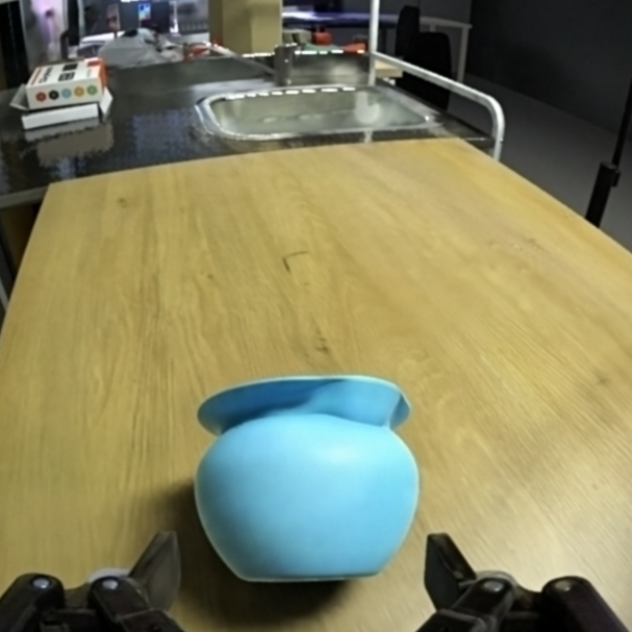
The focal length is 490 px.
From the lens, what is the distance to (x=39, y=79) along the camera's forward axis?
826 millimetres

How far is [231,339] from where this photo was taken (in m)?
0.366

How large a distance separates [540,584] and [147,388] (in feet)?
0.896

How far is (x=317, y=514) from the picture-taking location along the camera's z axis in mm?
166

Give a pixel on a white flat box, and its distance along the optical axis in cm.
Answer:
[52, 117], 85.1 cm

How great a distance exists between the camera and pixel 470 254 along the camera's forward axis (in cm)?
47.1

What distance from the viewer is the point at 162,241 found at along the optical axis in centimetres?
47.8

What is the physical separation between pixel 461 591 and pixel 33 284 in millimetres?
438

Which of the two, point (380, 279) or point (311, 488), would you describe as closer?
point (311, 488)

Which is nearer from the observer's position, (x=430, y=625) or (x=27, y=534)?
(x=430, y=625)

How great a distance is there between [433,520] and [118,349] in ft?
0.826

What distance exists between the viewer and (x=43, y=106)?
838 mm

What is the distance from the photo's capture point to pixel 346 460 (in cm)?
17.4

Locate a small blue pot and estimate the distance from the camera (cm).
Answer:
(305,485), 16.9 cm

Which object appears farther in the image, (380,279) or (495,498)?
(380,279)

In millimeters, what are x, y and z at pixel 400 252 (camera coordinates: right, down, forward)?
(82, -61, 470)

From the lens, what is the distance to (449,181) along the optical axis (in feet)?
2.018

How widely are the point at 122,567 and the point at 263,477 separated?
12.1cm

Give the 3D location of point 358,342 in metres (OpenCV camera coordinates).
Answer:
(0.032, 0.020, 0.368)
